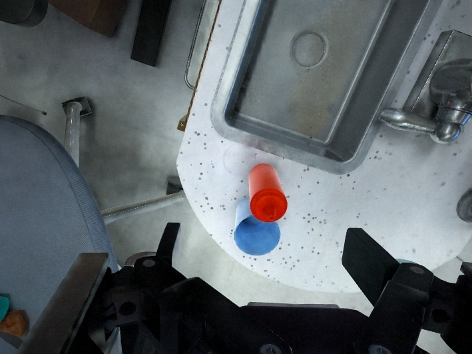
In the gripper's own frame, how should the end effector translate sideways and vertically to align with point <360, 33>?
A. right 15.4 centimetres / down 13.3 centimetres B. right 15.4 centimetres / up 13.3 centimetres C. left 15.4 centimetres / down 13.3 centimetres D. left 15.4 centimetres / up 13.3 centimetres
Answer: B. right 15.4 centimetres / up 13.3 centimetres
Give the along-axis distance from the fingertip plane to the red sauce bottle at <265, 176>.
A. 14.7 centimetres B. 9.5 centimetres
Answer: A. 14.7 centimetres
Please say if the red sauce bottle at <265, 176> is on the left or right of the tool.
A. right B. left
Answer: A. right
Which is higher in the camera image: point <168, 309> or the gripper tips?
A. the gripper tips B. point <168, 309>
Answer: A. the gripper tips
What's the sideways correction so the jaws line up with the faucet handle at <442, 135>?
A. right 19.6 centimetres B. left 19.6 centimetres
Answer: A. right 19.6 centimetres
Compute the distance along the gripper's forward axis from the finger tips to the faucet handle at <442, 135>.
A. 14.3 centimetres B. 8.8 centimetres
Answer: A. 14.3 centimetres
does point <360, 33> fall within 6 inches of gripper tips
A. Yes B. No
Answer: B. No
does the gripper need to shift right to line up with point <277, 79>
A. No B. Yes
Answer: B. Yes
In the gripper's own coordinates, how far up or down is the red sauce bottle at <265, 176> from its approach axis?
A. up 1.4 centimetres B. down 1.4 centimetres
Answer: B. down 1.4 centimetres
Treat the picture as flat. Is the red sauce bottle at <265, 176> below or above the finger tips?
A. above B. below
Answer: A. above
